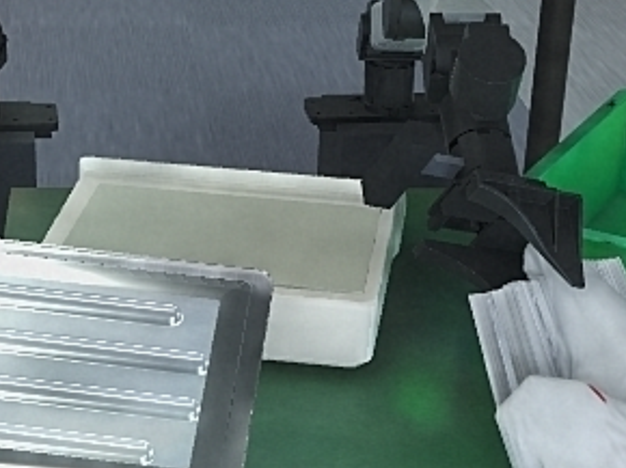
The real-world distance between the surface at (363, 320) and the weighing pan near (33, 372) is approximately 0.30 meters.
Measured from the camera, the weighing pan near (33, 372) is 1.35 meters away.
The 3D distance between the surface at (488, 57) and the surface at (98, 419) comes to 0.44 meters.
The range from the camera to the surface at (363, 320) is 1.48 meters.
